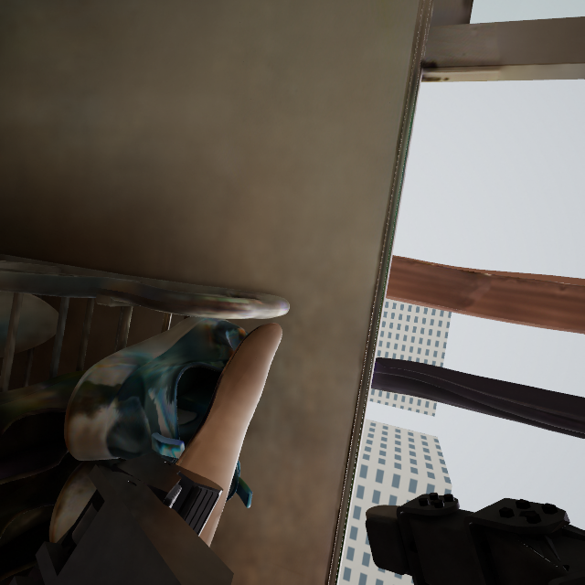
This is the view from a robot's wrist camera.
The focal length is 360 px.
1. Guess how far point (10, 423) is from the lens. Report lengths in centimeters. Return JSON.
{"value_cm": 33.5}
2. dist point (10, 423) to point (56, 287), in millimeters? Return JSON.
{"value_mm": 140}
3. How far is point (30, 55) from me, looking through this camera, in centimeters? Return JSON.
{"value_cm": 67.2}
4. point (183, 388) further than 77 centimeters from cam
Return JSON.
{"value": false}
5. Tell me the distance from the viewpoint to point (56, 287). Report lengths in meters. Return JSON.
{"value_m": 0.314}
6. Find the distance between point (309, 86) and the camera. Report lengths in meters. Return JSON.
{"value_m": 0.512}
